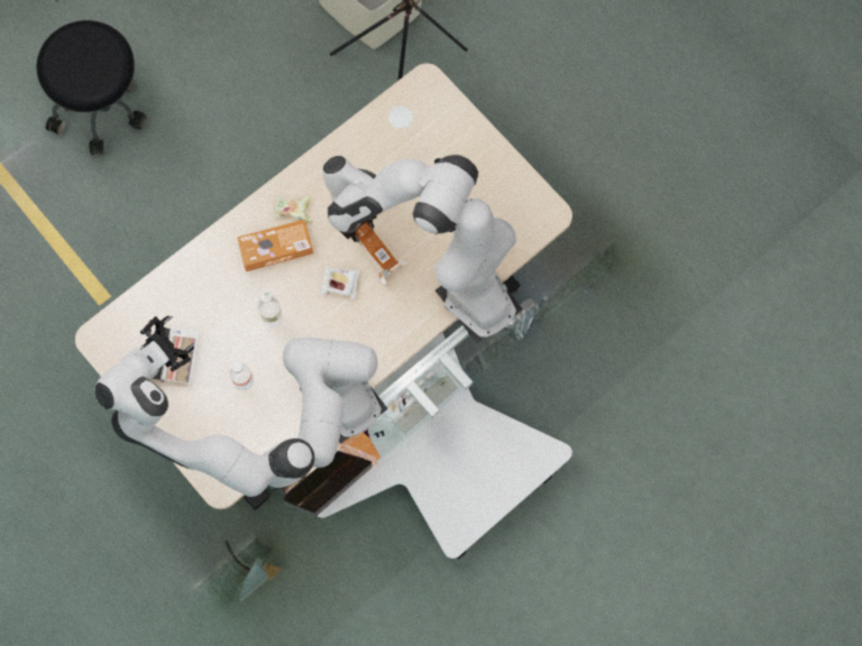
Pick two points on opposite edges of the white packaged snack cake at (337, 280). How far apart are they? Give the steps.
Actual size ≈ 9.7 cm
Endpoints: (324, 279), (356, 283)
Apparent size = √((356 - 324)² + (283 - 279)²) = 32 px
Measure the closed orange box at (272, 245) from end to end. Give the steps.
Actual size ≈ 20.9 cm
Endpoints: (241, 254), (309, 236)
Apparent size = √((309 - 241)² + (254 - 236)²) = 70 px
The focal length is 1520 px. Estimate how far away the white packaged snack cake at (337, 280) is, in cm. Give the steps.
Depth = focal length · actual size / apparent size = 1520 · 9.7 / 32 = 460.7 cm
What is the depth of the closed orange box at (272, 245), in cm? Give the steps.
Depth = focal length · actual size / apparent size = 1520 · 20.9 / 70 = 453.8 cm
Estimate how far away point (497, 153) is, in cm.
467.2
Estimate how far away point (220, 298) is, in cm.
453.4
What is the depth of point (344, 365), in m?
4.074
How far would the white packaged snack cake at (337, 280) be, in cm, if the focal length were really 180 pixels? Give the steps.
Depth = focal length · actual size / apparent size = 180 · 9.7 / 32 = 54.6 cm
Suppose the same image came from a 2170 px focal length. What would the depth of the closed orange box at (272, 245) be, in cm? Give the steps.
Depth = focal length · actual size / apparent size = 2170 · 20.9 / 70 = 647.9 cm
